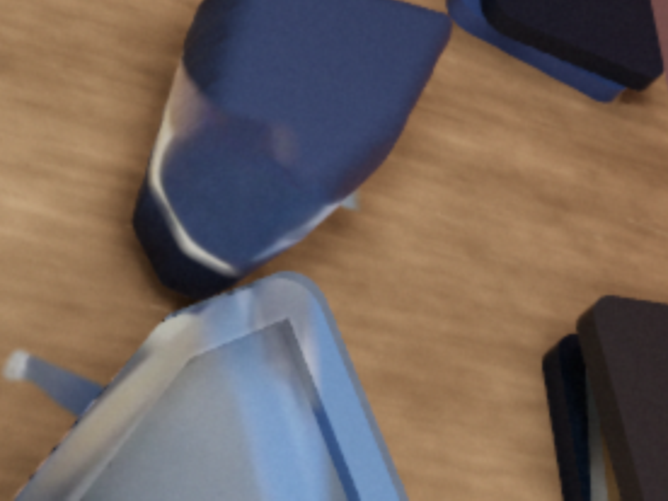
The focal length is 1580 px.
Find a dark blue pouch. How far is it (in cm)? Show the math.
Location: (274, 68)
Edge pixels: (164, 108), (372, 172)
Apparent span = √((372 − 164)² + (172 − 108)²) = 218 px
Physical span ≈ 5.5 cm
Depth = focal length × physical span / apparent span = 1580 × 5.5 / 218 = 39.9 cm
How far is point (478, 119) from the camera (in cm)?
49.2
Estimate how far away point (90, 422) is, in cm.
29.0
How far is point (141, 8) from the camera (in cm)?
44.2
